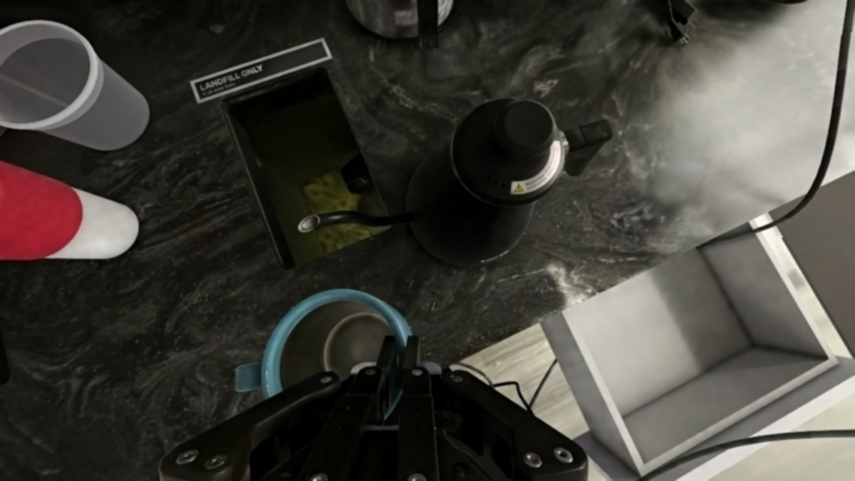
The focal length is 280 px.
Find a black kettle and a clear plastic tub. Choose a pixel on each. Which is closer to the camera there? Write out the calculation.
Black kettle: at (437, 209), depth ≈ 25.7 cm
Clear plastic tub: at (34, 83), depth ≈ 31.2 cm
Depths: 25.7 < 31.2
Answer: black kettle
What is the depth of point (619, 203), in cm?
37.1
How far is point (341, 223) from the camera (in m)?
0.21
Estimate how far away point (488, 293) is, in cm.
34.4
